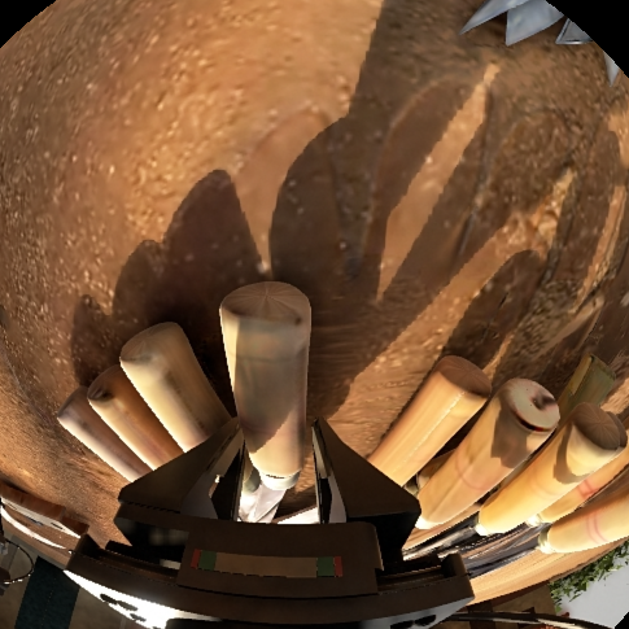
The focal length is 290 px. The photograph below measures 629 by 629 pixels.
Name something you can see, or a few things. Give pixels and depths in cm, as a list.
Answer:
- sickle (272, 350): 9.1 cm

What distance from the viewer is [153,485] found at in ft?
0.209

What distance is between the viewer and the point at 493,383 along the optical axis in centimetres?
14.3

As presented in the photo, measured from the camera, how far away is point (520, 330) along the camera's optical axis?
0.409 feet

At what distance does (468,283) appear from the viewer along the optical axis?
11.5 centimetres

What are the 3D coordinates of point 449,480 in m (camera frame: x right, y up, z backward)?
(0.064, -0.074, -0.109)

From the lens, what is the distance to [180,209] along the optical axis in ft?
0.323

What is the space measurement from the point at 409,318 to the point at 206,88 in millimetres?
122

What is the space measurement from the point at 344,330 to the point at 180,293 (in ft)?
0.239

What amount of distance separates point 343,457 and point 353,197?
3.59 inches

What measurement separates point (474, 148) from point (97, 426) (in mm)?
235

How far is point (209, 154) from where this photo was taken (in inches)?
3.51

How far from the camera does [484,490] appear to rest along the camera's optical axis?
9.7 cm

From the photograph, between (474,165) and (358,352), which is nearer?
(474,165)

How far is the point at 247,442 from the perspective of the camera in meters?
0.123

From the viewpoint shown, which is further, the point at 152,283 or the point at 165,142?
the point at 152,283

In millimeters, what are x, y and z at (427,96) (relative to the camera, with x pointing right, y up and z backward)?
(41, 79, -79)
